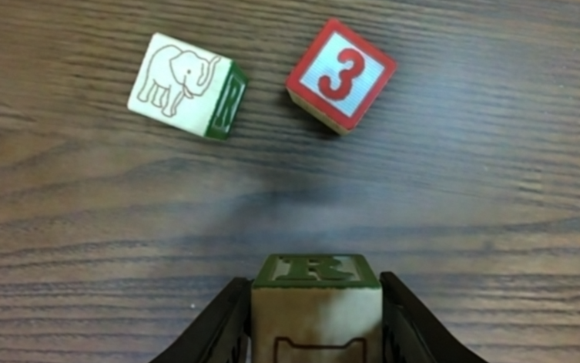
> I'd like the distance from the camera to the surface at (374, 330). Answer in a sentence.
The surface at (374, 330) has a depth from the camera of 0.08 m.
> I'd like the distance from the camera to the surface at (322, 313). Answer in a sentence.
The surface at (322, 313) has a depth from the camera of 0.08 m.
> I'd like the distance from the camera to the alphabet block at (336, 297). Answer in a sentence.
The alphabet block at (336, 297) has a depth from the camera of 0.08 m.
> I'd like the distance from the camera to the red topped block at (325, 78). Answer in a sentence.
The red topped block at (325, 78) has a depth from the camera of 0.12 m.
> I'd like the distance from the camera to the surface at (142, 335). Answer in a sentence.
The surface at (142, 335) has a depth from the camera of 0.16 m.
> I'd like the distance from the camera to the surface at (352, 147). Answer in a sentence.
The surface at (352, 147) has a depth from the camera of 0.15 m.
